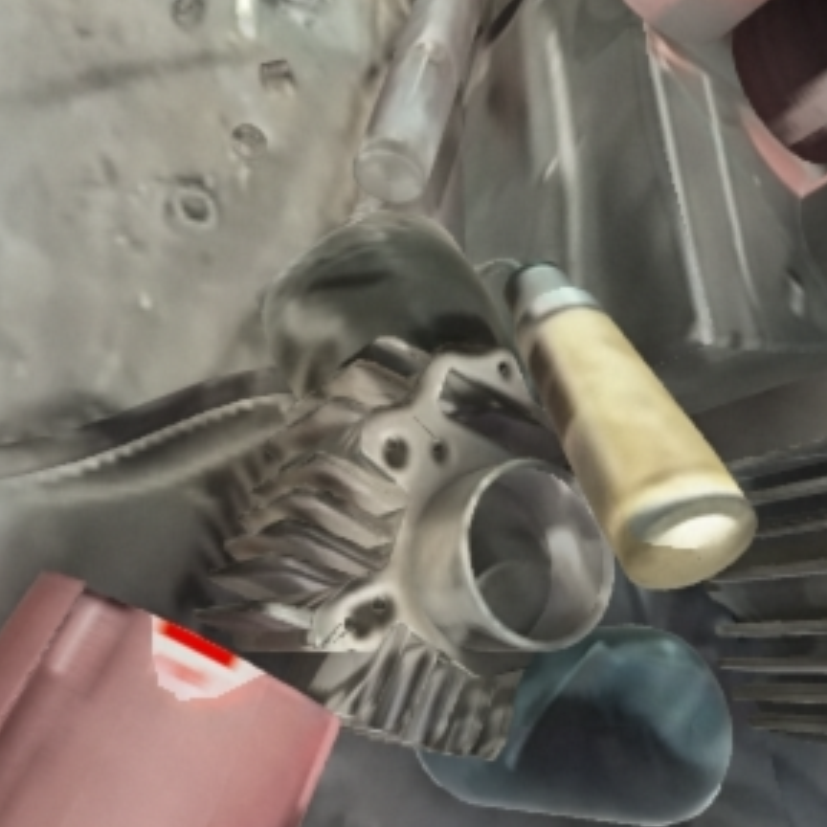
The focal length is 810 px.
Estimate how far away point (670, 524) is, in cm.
19.1
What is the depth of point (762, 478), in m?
0.252
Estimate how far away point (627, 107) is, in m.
0.278
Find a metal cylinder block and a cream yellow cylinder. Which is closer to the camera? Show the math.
Metal cylinder block: pixel (495, 532), depth ~ 24.4 cm
Cream yellow cylinder: pixel (661, 515), depth ~ 19.0 cm
Compare the depths: 19.0 < 24.4
Answer: cream yellow cylinder
